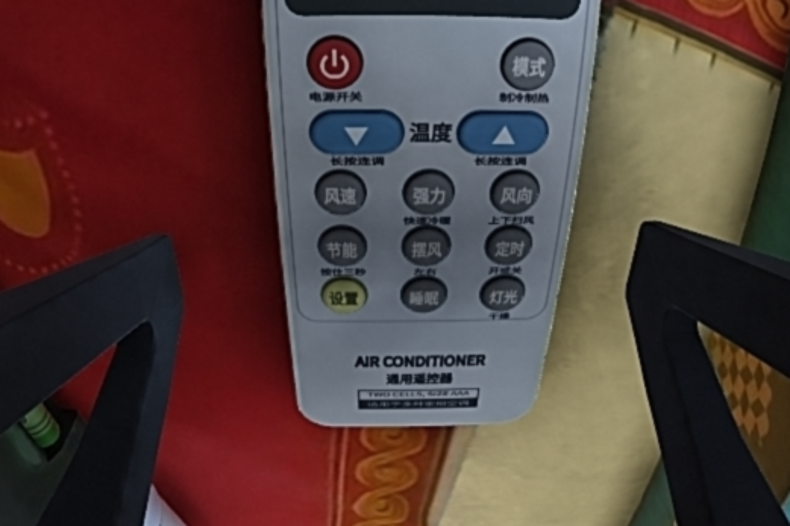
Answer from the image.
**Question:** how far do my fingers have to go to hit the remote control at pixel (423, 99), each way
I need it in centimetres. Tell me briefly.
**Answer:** Approximately 0.3 centimetres right, 2.1 centimetres up and 1.7 centimetres forward.

